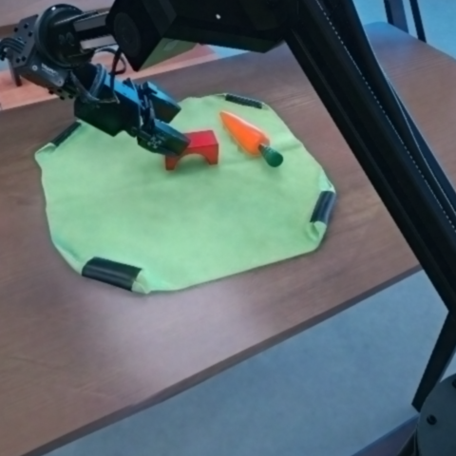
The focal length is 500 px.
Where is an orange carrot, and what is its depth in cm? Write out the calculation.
Position in the image: (250, 133)
Edges: (241, 147), (259, 129)
Span in the image = √((259 - 241)² + (147 - 129)²) = 25 px
Real span ≈ 2.9 cm
Depth = focal length × real span / span in the image = 500 × 2.9 / 25 = 58.0 cm
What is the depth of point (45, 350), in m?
0.391
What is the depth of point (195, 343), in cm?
39.8
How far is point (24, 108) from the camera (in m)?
0.649
